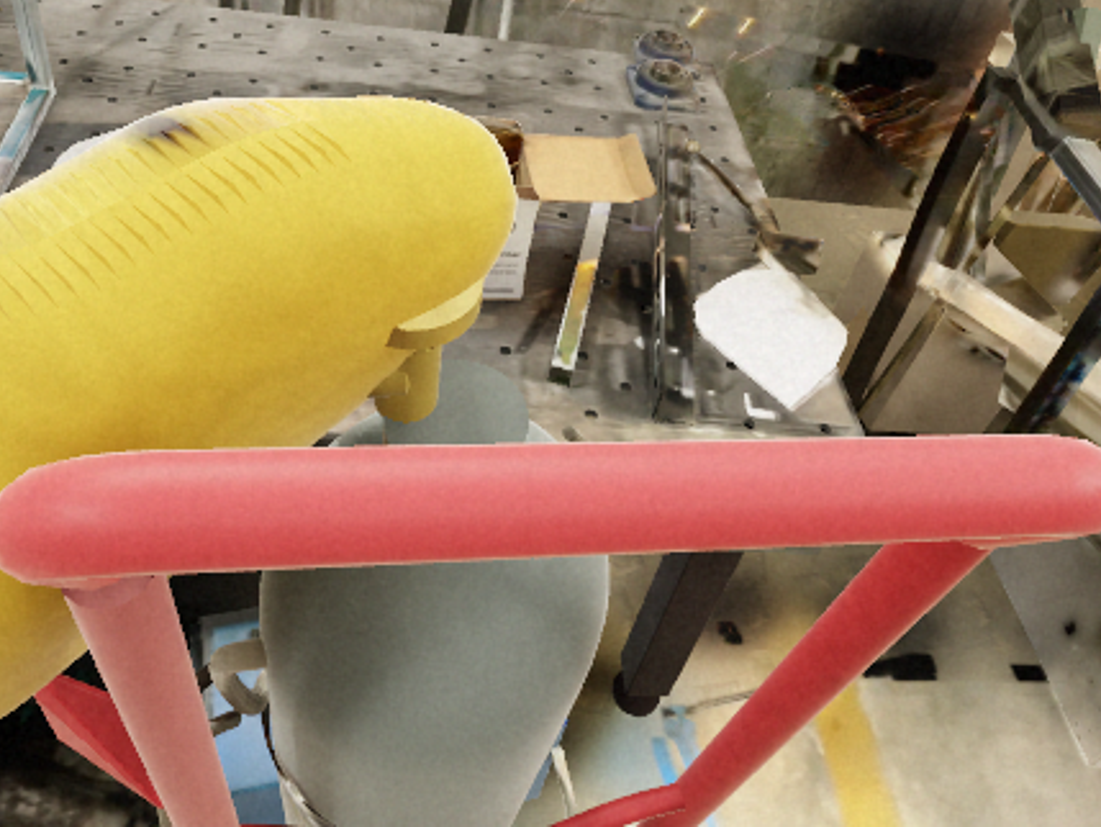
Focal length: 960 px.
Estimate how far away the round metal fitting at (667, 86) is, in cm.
173.1
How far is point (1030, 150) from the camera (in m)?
1.997
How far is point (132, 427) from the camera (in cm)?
31.3
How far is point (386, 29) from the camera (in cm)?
181.0
